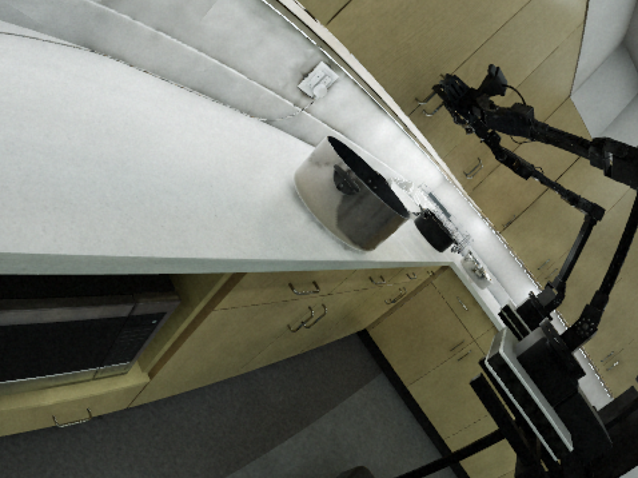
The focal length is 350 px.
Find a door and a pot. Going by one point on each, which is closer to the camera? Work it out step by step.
Door: pixel (629, 294), depth ≈ 160.8 cm
Pot: pixel (347, 182), depth ≈ 69.9 cm
Compare the depths: 69.9 < 160.8
Answer: pot
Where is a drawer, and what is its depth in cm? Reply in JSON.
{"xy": [60, 413], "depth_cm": 61.9}
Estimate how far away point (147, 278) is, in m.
0.575
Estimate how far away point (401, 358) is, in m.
2.173
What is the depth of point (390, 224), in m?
0.815
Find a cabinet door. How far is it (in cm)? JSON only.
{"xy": [514, 43], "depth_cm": 86.4}
